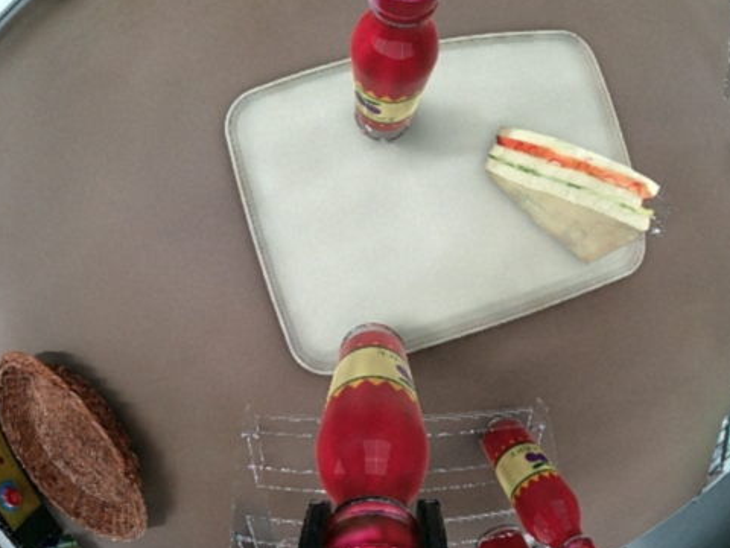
Input: Give me the range from the camera to the spot at (272,497). Measure in cm. A rough figure will do. Just the number.
Output: 34
Input: Tell me the distance from the viewpoint to the brown wicker basket @ (93,417). Measure in cm. A rough figure will do. Just the number.
Output: 26
Input: How far does the sandwich @ (545,169) lie from the point of view of this shot? Measure in cm. A rough figure will do. Just the number.
Output: 24
